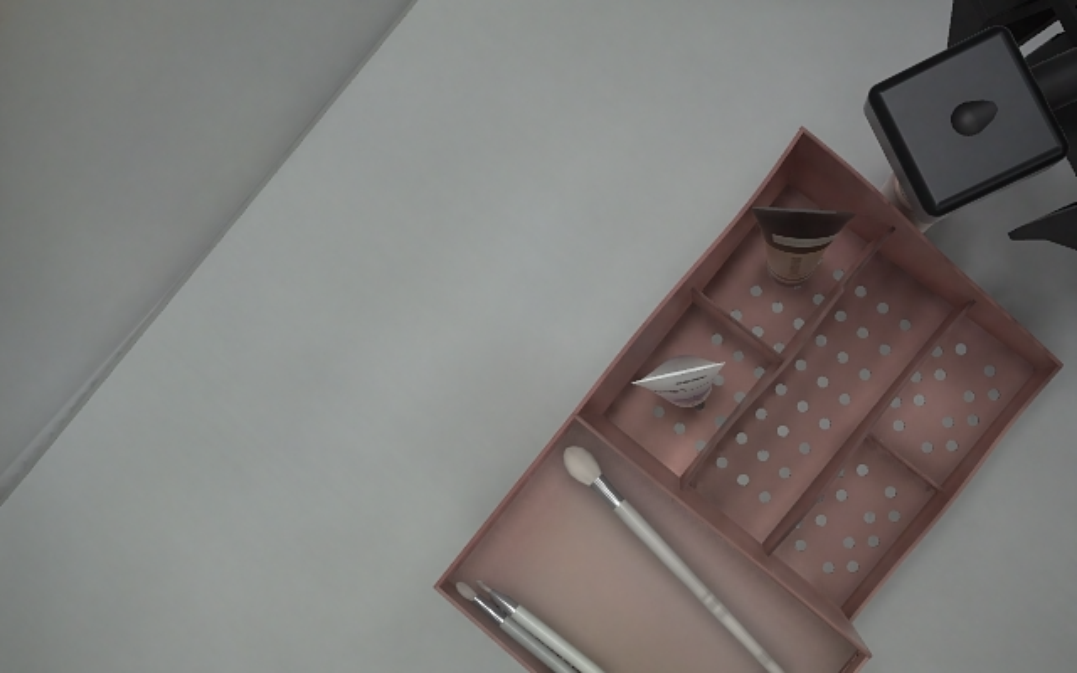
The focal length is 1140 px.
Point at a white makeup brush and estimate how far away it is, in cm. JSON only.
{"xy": [586, 468], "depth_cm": 50.5}
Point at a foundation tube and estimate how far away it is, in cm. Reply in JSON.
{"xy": [808, 231], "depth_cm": 47.8}
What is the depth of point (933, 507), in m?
0.558
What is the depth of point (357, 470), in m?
0.625
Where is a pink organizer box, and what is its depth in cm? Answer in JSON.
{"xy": [709, 529], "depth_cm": 50.3}
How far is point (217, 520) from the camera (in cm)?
63.5
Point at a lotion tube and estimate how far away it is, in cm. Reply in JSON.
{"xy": [685, 387], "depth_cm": 48.8}
